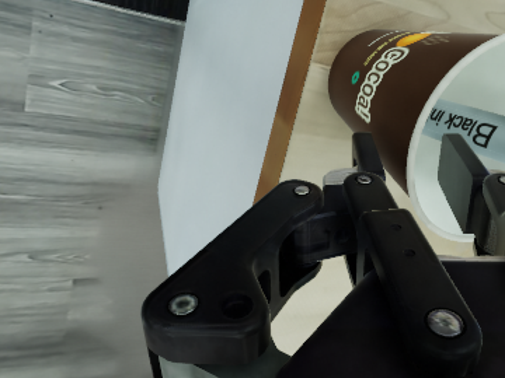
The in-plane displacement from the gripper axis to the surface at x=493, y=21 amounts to 0.08 metres to the right and 0.03 metres up.
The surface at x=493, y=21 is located 0.16 metres from the end effector's fingertips.
